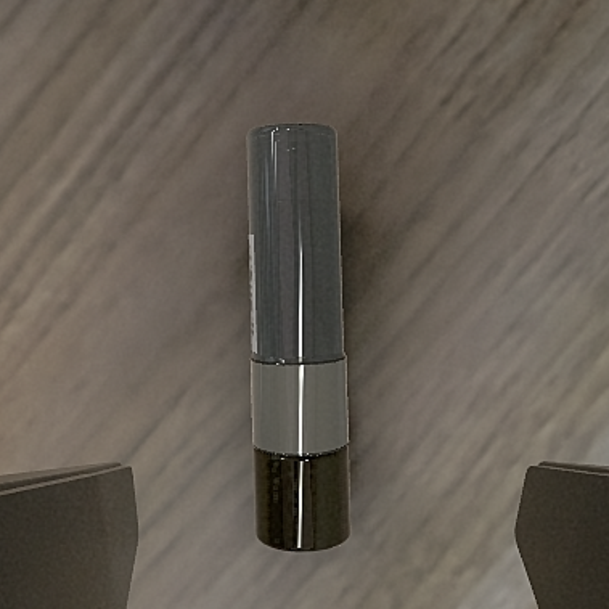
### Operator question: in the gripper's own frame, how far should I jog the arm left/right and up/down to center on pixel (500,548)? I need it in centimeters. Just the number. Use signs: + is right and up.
(3.9, -5.8)

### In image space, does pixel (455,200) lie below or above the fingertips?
above

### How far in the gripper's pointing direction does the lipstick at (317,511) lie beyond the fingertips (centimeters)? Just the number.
3.2

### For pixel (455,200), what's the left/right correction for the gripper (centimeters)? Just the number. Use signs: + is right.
3.0

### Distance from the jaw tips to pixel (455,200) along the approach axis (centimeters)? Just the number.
7.4

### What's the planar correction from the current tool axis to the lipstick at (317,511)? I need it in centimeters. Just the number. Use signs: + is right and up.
(0.2, -3.7)

